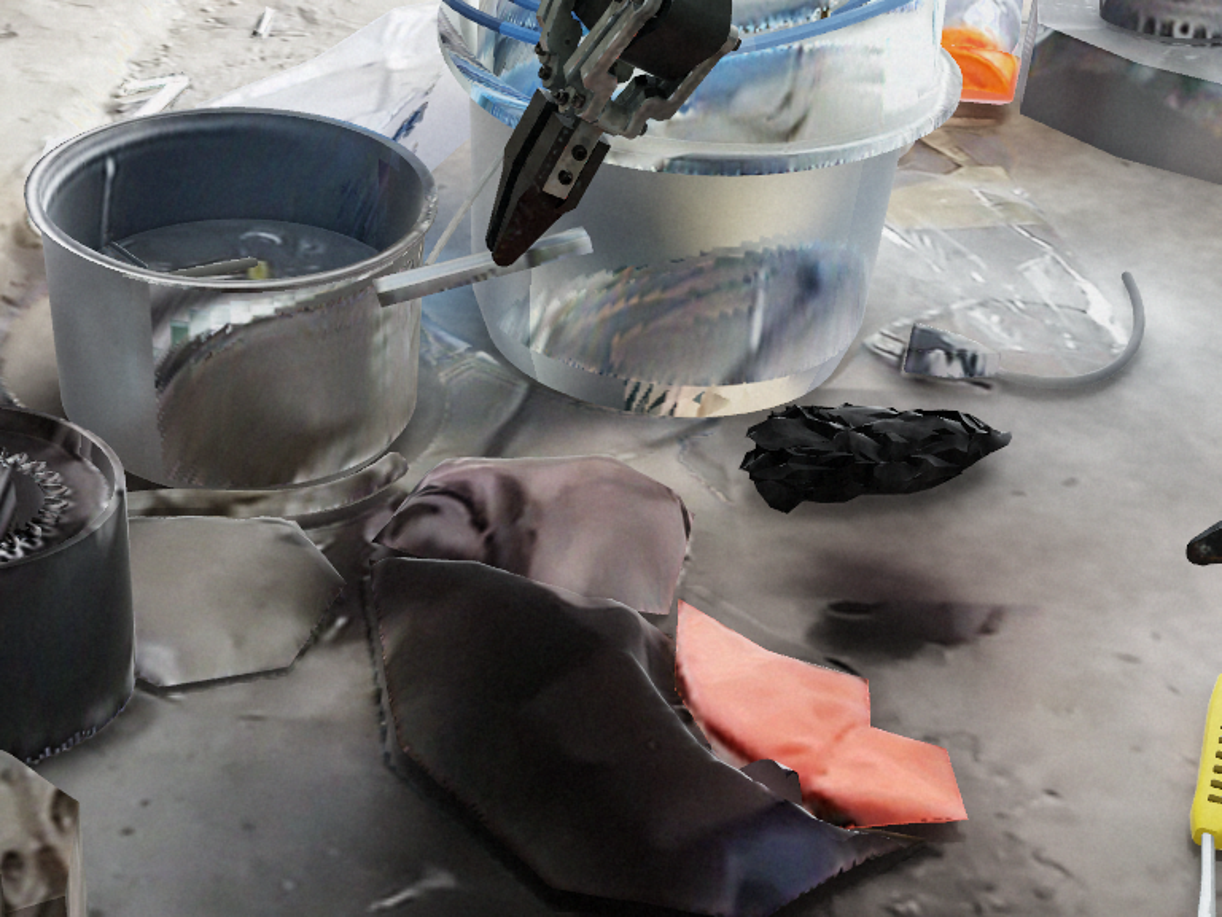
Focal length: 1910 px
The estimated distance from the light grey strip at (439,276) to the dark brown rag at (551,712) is 163 millimetres.
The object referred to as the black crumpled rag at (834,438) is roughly 117 millimetres long.
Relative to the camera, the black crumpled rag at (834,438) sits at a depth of 835 millimetres.
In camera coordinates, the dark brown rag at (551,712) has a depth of 657 millimetres.
